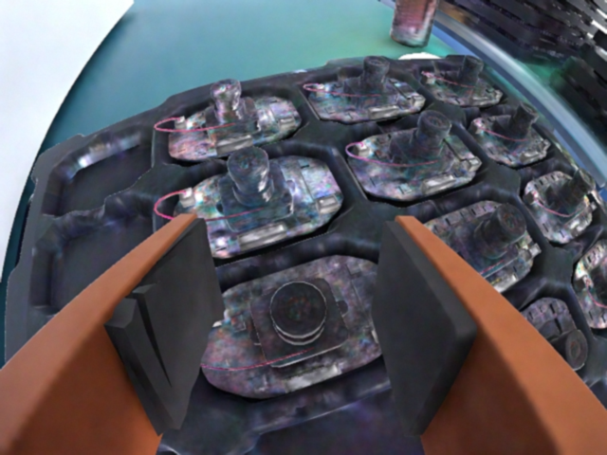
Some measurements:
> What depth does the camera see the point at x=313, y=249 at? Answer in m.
0.100 metres.
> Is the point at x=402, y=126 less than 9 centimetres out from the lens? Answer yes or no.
No.
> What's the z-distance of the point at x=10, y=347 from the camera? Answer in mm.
72 millimetres.
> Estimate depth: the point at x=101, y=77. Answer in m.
0.237 metres.
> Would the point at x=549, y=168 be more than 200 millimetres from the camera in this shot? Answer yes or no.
No.
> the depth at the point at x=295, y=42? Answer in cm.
24.9 centimetres.
